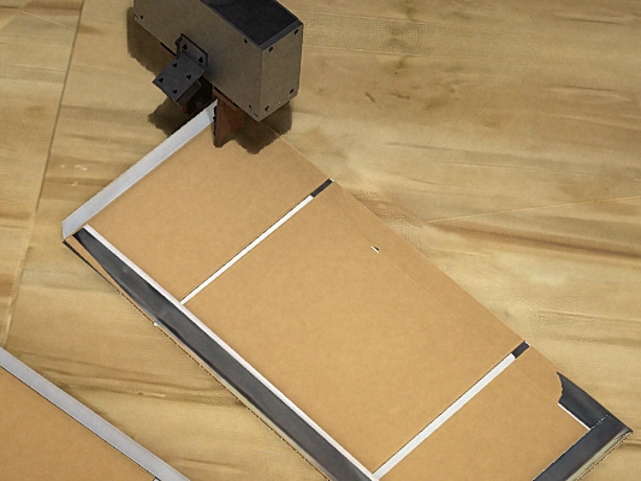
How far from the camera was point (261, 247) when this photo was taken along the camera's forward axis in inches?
96.36

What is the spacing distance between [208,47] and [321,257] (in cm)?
19.1

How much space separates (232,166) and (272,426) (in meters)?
0.244

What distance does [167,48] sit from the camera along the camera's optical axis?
8.034ft

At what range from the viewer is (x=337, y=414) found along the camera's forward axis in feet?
7.748

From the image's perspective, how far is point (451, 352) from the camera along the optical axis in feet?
7.836

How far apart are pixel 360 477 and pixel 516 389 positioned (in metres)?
0.144

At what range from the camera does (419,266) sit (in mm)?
2433

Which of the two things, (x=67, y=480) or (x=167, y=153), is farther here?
(x=167, y=153)

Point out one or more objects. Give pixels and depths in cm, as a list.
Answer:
- brown cardboard panels [183, 243]: 245.1 cm

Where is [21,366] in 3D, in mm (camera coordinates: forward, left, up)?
(2374, 229, -96)

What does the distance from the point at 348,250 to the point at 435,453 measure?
196mm

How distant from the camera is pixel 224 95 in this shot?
2.421 m

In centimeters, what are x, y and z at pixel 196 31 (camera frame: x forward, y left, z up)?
(239.0, 9.6, 16.1)

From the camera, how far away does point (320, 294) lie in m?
2.422

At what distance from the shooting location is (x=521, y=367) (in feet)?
7.807

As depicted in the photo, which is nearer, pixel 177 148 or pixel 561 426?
pixel 561 426
